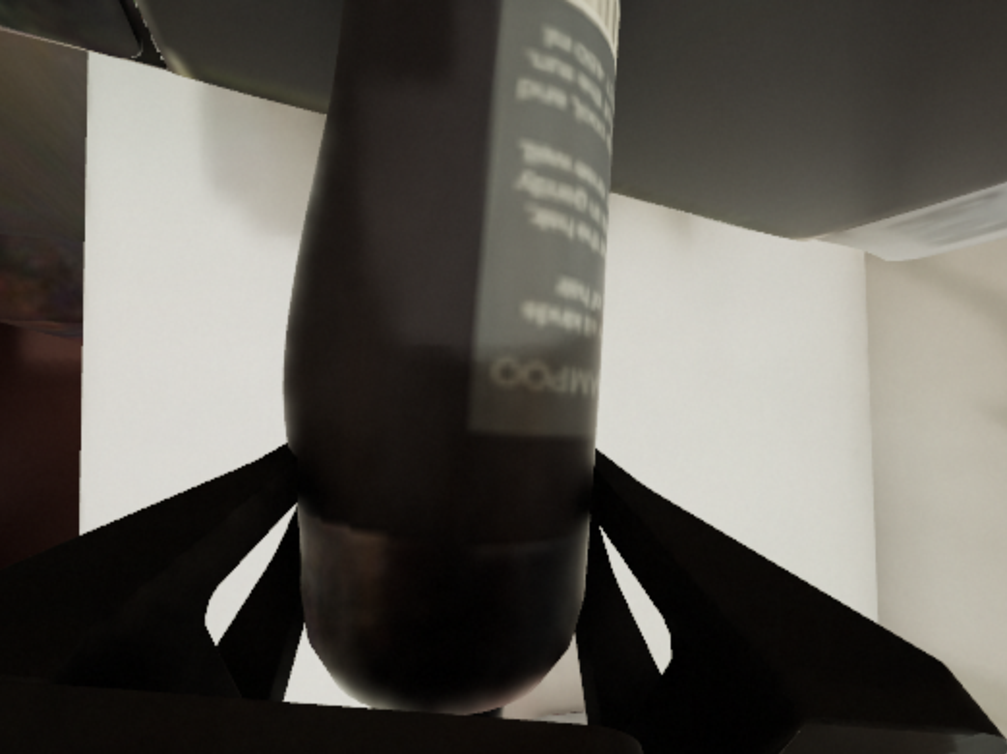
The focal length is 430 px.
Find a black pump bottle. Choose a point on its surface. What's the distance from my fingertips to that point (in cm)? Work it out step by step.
Where the fingertips would meet: pixel (451, 443), depth ≈ 11.8 cm
Black pump bottle: pixel (457, 331), depth ≈ 7.2 cm
Ahead = object depth - fingertip depth = 7.2 - 11.8 = -4.6 cm
Right of the fingertips ≈ 0.1 cm
Down from the fingertips ≈ -2.4 cm
Total distance = sqrt(ahead^2 + right^2 + down^2) = sqrt((-4.6)^2 + 0.1^2 + (-2.4)^2) = 5.2 cm
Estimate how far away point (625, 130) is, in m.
0.176
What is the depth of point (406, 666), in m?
0.069
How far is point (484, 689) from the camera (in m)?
0.071
